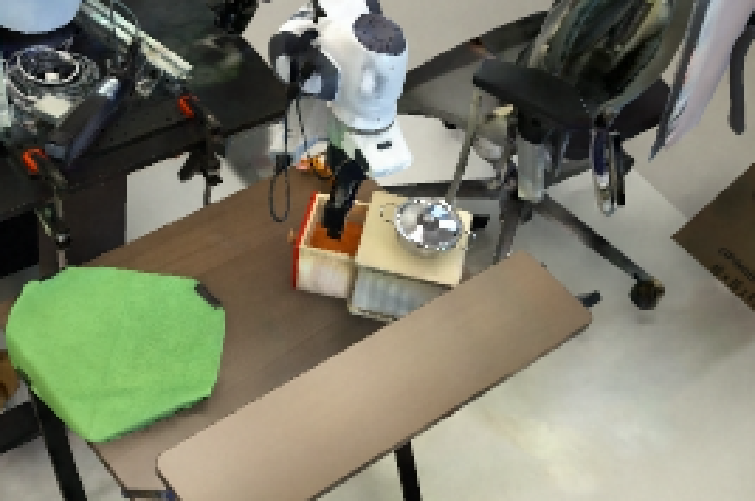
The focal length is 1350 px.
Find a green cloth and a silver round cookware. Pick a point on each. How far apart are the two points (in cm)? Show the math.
Green cloth: pixel (133, 375), depth: about 183.4 cm
Silver round cookware: pixel (443, 232), depth: about 190.6 cm
Offset in the image plane: about 46.7 cm
Depth offset = 190.6 - 183.4 = 7.2 cm
Straight-line distance = sqrt(offset in the image plane^2 + depth offset^2) = sqrt(46.7^2 + 7.2^2) = 47.3 cm
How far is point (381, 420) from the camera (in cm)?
169.0
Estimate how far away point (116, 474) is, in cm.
173.1
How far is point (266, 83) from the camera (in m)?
2.23
